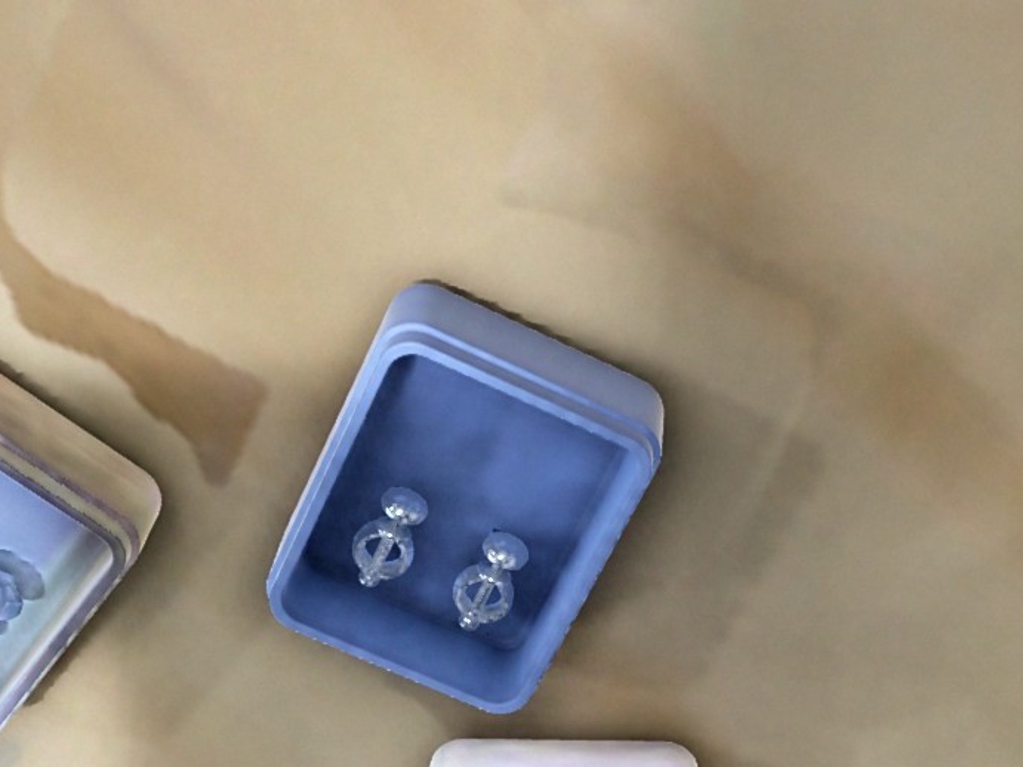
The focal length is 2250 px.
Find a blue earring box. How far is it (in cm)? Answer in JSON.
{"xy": [387, 529], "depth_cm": 15.6}
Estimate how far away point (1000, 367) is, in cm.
15.7
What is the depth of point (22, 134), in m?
0.149
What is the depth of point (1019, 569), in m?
0.165
